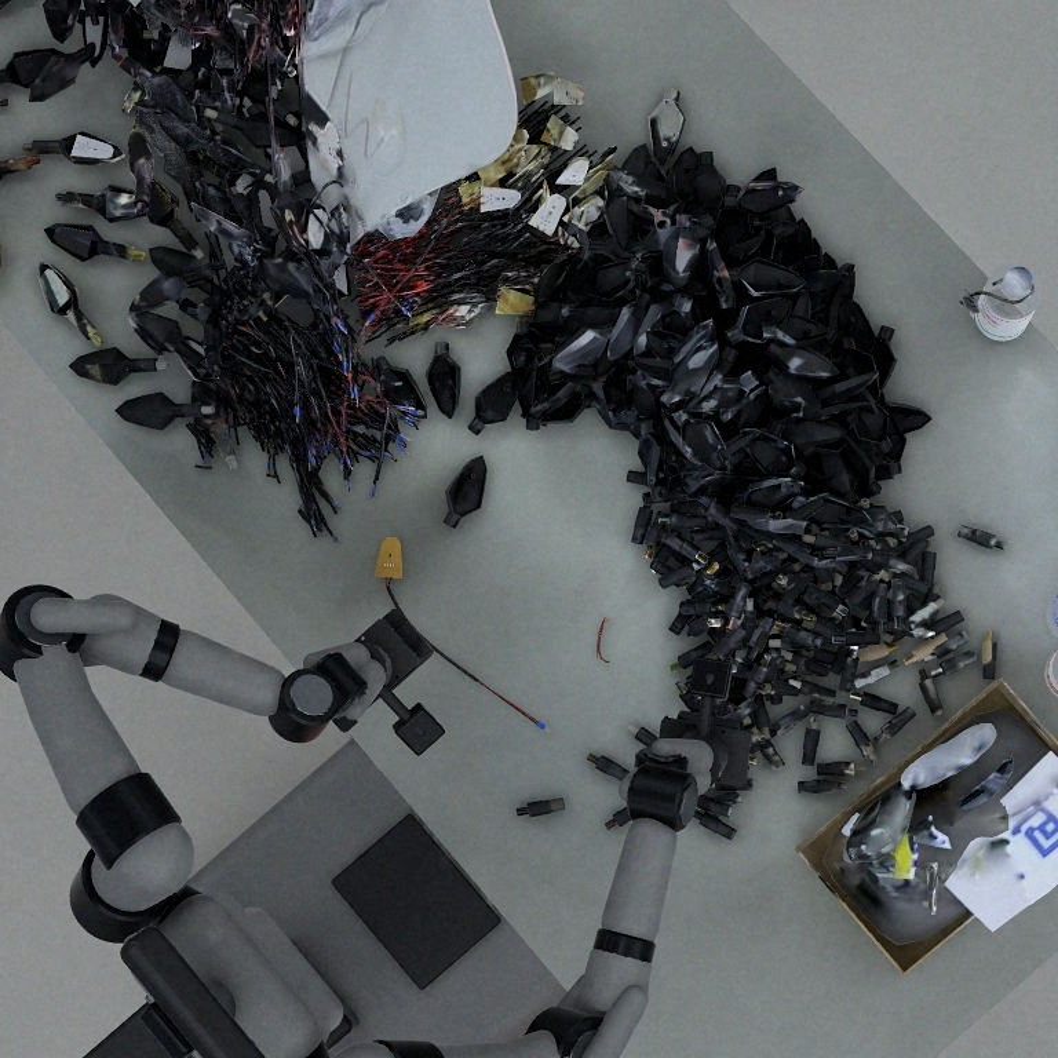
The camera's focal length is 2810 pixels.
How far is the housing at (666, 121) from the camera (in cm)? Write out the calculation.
Physical size ≈ 8.6 cm
Edge pixels: (654, 158), (677, 89)
Apparent size = sqrt((677 - 654)^2 + (158 - 89)^2) = 73 px
Depth = focal length * physical size / apparent size = 2810 * 8.6 / 73 = 331.0 cm
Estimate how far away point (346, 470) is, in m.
3.369
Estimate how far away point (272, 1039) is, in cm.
278.8
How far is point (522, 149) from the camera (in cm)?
332.8
